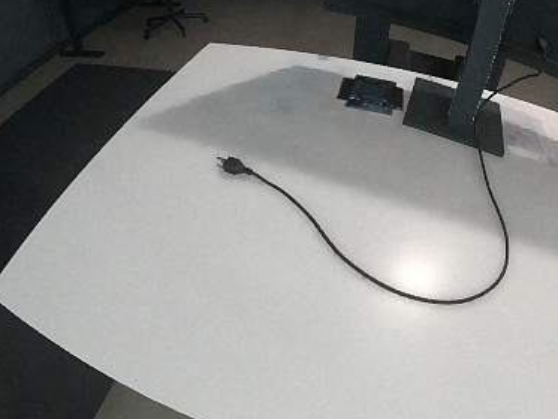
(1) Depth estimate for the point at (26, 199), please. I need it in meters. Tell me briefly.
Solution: I'd say 1.53 meters.
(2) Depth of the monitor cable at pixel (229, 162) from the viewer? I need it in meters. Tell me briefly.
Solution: Depth: 0.58 meters.
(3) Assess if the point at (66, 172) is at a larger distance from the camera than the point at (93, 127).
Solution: Nope.
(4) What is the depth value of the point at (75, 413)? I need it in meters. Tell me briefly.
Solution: 0.80 meters.
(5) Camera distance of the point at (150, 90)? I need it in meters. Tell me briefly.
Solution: That's 2.15 meters.
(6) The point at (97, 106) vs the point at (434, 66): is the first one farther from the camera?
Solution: Yep.
